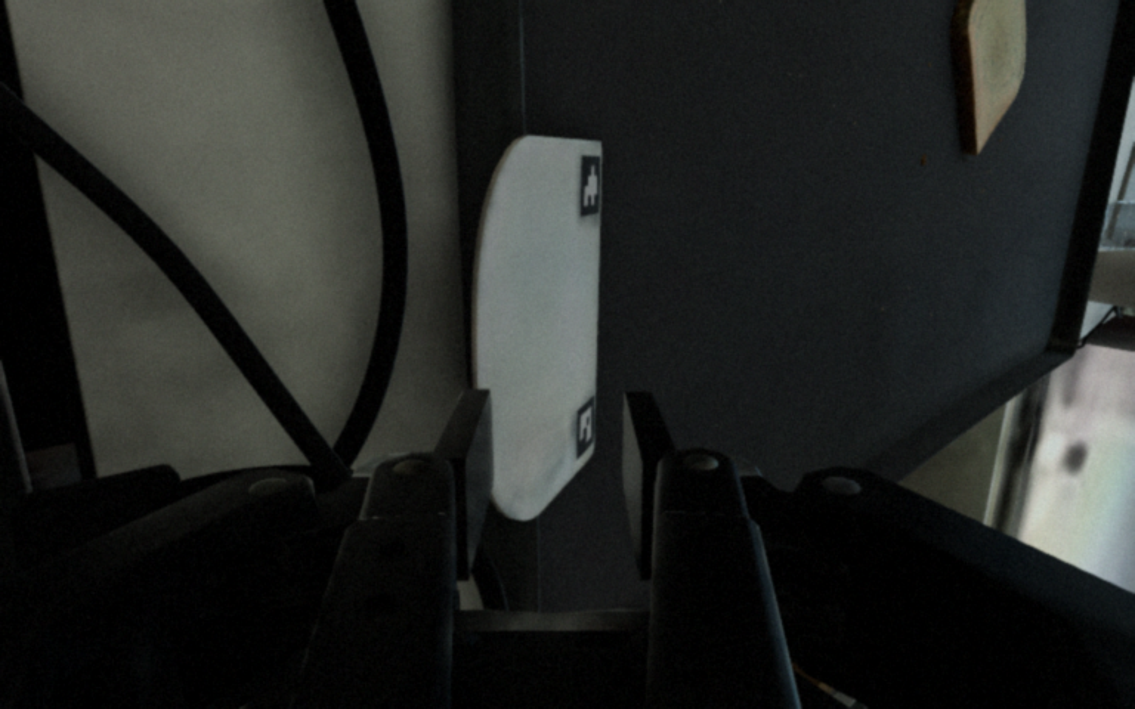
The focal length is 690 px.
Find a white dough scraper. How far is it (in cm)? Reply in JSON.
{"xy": [553, 209], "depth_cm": 20.8}
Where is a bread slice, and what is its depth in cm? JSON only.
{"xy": [968, 108], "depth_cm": 45.4}
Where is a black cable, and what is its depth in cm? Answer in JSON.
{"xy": [186, 284], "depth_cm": 14.2}
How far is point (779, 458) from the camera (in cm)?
38.9
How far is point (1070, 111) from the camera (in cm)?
65.1
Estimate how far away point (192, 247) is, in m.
0.164
